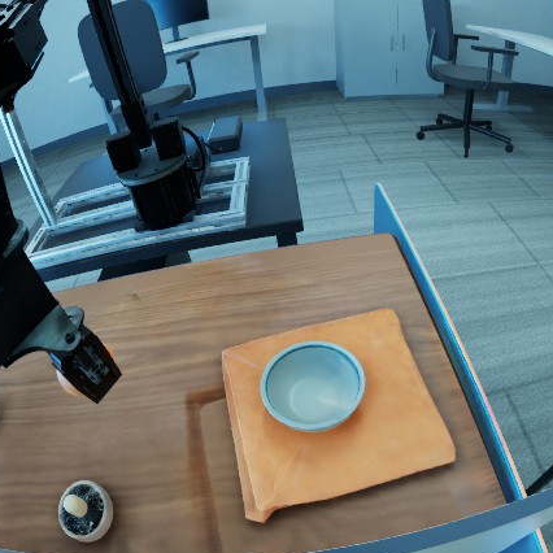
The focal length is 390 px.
[INFO] camera-to-grey green bowl at <301, 391> distance: 27.7 cm.
[INFO] real distance the spot at pixel <7, 260> to the grey green bowl at <301, 391>: 21.1 cm.
[INFO] the spot at pixel <380, 305> to the spot at pixel <417, 416> straight line: 11.8 cm.
[INFO] depth at the spot at pixel <380, 305>: 34.1 cm.
[INFO] extra camera distance the spot at pixel <25, 414> compared to the spot at pixel <7, 260>: 16.0 cm.
[INFO] the spot at pixel <417, 416> depth estimate: 24.6 cm.
